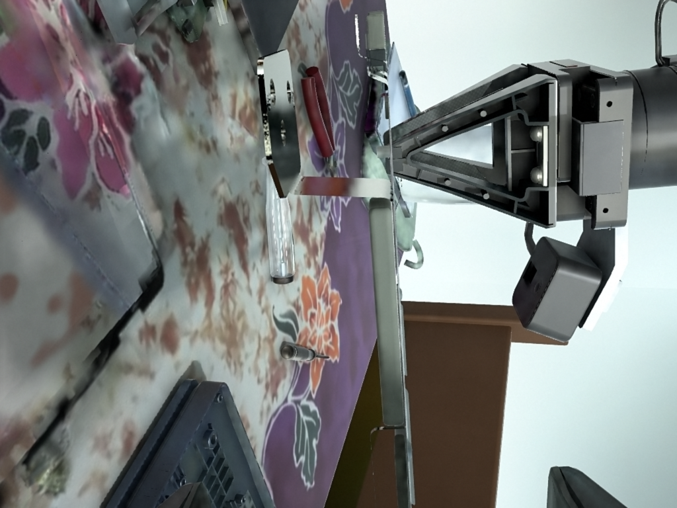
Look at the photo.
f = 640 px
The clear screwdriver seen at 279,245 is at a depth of 41.3 cm.
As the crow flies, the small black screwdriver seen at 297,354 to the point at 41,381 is 22.8 cm.
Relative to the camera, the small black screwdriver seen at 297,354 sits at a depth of 44.7 cm.
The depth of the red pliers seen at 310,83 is 46.4 cm.
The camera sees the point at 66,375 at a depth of 24.7 cm.
